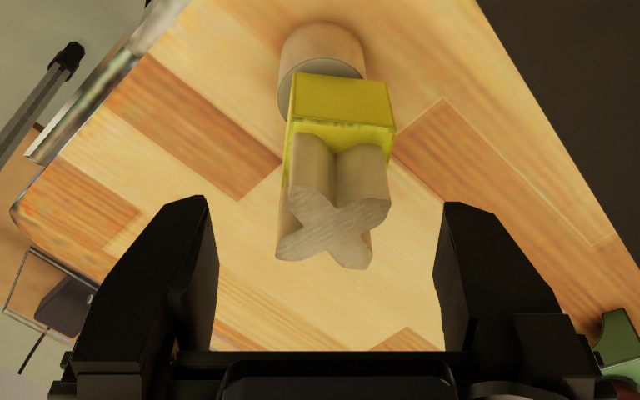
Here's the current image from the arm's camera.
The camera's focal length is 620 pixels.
Prompt: Which way should the end effector shift to line up with point (410,149), left or right?
Response: right

Prompt: Could you estimate how far the yellow cube at (322,107) is from the fingertips of the gripper (inches)? Just the number.
Response: 1.6

Prompt: Forward gap along the tool axis between gripper tips and point (515,236) (inches)? Just the number.
Response: 3.5

Prompt: How much approach distance remains between the fingertips and the beige round block at (314,37) (inches)? Just the number.
Response: 2.9

Prompt: Which way should I jog the tool to line it up with point (636,317), left or right?
Response: right

